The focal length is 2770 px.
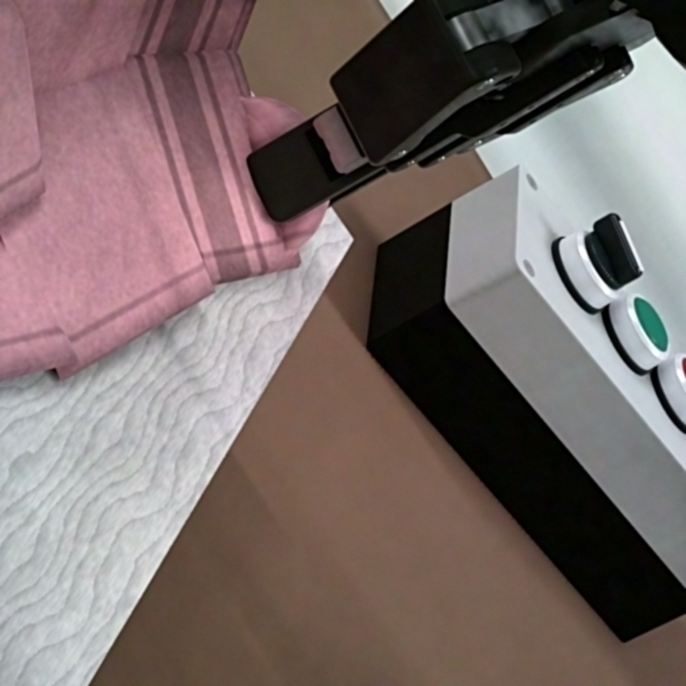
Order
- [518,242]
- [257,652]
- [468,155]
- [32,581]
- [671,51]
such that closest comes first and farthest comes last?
[32,581] → [671,51] → [257,652] → [518,242] → [468,155]

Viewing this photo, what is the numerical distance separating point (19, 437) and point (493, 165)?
24.59 inches

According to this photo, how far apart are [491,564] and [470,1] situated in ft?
1.144

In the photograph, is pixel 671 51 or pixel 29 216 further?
pixel 671 51

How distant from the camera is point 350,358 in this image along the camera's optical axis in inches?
39.01

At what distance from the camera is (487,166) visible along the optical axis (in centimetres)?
122.3

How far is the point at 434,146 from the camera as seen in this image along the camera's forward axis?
754 millimetres

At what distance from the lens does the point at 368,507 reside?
3.099ft

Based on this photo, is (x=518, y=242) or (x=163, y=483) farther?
(x=518, y=242)

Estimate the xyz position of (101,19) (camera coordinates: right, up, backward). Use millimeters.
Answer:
(-61, 82, -698)

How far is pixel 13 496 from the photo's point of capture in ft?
2.019

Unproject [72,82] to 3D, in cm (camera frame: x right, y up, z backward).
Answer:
(-6.8, 6.6, -69.9)

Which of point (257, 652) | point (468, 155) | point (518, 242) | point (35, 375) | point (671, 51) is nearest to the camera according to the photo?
point (35, 375)

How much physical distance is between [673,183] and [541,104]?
28.16 inches

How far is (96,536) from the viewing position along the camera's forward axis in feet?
2.091

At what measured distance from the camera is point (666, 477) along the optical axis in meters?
1.029

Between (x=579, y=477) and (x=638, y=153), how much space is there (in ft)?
1.392

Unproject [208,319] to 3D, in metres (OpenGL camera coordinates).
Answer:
(-0.036, 0.006, -0.738)

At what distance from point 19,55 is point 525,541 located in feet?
1.469

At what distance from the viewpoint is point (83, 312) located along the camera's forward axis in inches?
26.31

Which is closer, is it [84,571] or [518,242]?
[84,571]

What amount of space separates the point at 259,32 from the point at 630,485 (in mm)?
224

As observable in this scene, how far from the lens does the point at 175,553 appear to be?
2.686ft
